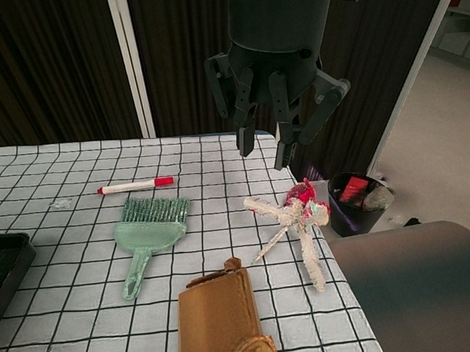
### How far back from the lens is the red box at (x=350, y=195)? Report lengths in mm. Answer in JSON.
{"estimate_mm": 1046}

### how wide would u say the crumpled paper at (x=379, y=193) is
Report lengths in mm. Answer in JSON.
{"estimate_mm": 83}

### The brown package at (x=221, y=324) or the green hand brush at (x=153, y=235), which one's closer? Answer in JSON.
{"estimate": "brown package"}

### Guess how far the crumpled paper at (x=379, y=193) is from the lens. Report lengths in mm. Answer in JSON.
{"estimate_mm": 1037}

